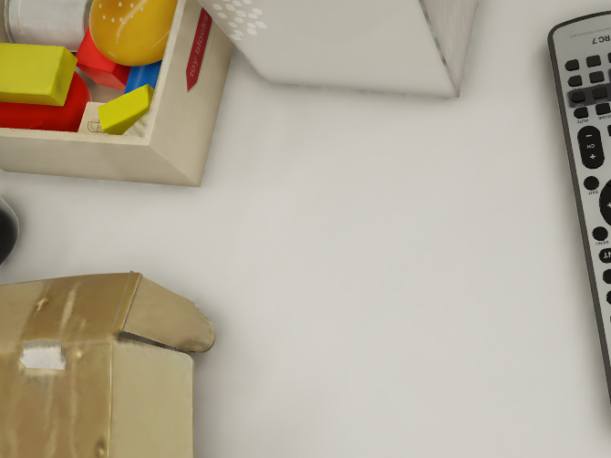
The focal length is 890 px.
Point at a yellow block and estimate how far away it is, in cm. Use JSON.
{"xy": [36, 63], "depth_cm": 47.4}
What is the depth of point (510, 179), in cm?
45.0
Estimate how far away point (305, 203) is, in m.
0.476
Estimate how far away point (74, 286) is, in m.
0.447
